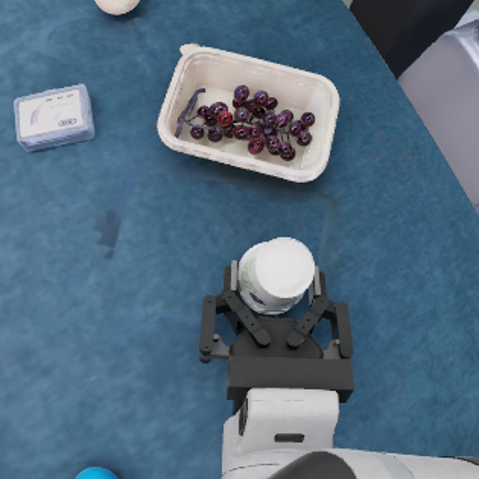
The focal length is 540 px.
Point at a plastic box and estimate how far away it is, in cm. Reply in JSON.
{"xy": [63, 105], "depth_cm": 58.2}
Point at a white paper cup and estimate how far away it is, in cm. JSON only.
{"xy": [275, 279], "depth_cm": 45.6}
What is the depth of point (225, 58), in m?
0.586
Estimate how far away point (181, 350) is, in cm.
53.6
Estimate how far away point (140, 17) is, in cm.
65.8
